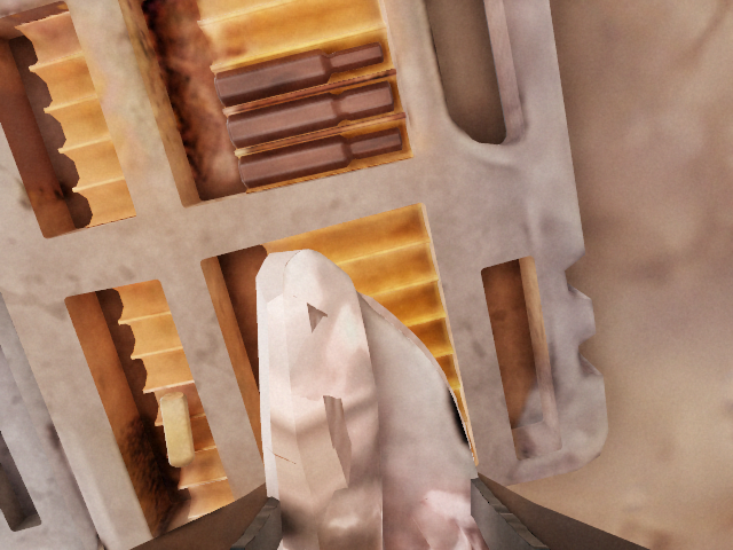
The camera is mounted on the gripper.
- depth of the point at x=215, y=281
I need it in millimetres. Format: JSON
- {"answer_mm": 208}
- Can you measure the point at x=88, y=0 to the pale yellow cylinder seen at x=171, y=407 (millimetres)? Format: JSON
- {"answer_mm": 133}
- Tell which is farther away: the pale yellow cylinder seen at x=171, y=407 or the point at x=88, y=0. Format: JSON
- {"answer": "pale yellow cylinder seen at x=171, y=407"}
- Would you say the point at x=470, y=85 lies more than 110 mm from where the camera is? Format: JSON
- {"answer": true}
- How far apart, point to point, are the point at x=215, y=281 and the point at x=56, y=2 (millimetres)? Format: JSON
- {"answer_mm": 98}
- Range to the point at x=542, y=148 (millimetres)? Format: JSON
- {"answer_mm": 188}
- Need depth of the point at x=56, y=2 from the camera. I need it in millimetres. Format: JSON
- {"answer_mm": 177}
